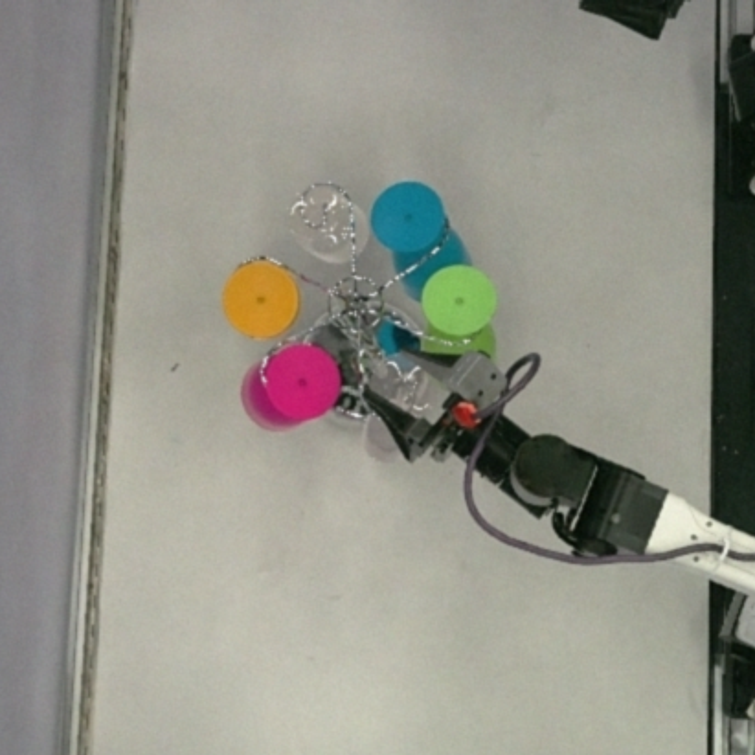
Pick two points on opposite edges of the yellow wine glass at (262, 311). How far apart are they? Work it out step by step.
Real span ≈ 7.7 cm
Edges: (262, 263), (262, 339)
Span in the image = 339 - 263 = 76 px
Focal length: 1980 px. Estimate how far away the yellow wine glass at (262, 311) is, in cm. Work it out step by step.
Distance = focal length * real span / span in the image = 1980 * 7.7 / 76 = 200.6 cm
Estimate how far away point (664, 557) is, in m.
1.78
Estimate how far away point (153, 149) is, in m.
2.37
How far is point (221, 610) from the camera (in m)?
2.28
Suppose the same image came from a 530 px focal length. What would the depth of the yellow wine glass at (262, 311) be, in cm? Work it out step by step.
Distance = focal length * real span / span in the image = 530 * 7.7 / 76 = 53.7 cm
